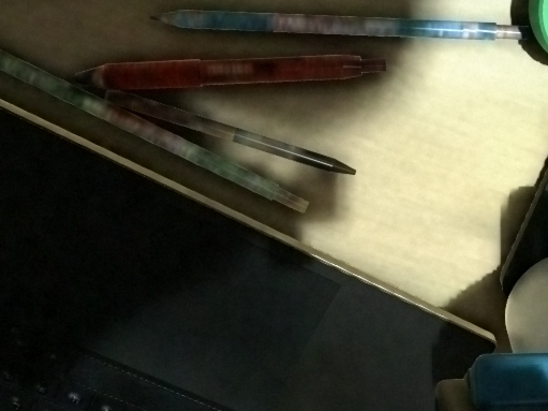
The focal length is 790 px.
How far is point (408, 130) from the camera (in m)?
0.415
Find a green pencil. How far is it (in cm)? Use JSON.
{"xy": [15, 67], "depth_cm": 38.5}
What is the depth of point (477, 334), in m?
0.448
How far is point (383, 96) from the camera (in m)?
0.408
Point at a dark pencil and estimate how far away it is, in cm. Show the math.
Position in the image: (189, 119)
Endpoints: (105, 93), (356, 172)
Span in pixels = √((356 − 105)² + (172 − 93)²) = 263 px
Actual span ≈ 13.1 cm
Distance = focal length × actual span / span in pixels = 790 × 13.1 / 263 = 39.3 cm
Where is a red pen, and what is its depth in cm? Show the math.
Position in the image: (176, 73)
Endpoints: (75, 78), (385, 64)
Span in pixels = √((385 − 75)² + (78 − 64)²) = 310 px
Actual span ≈ 15.2 cm
Distance = focal length × actual span / span in pixels = 790 × 15.2 / 310 = 38.7 cm
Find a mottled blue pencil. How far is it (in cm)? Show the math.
Position in the image: (411, 30)
Endpoints: (150, 17), (529, 33)
Span in pixels = √((529 − 150)² + (33 − 17)²) = 379 px
Actual span ≈ 18.5 cm
Distance = focal length × actual span / span in pixels = 790 × 18.5 / 379 = 38.6 cm
